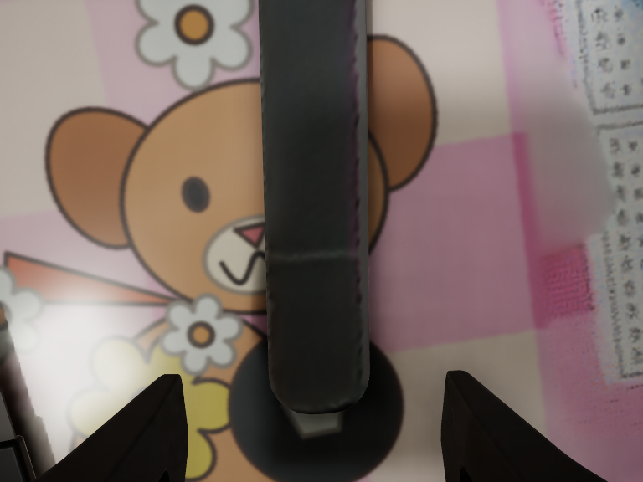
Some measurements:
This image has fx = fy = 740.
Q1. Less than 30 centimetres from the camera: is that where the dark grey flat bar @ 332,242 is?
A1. yes

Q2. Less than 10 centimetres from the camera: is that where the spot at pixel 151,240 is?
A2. no

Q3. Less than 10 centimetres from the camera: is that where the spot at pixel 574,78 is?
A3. no

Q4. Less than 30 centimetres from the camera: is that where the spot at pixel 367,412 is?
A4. yes

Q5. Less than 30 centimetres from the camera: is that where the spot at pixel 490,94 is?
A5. yes

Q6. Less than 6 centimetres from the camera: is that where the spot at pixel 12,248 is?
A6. no

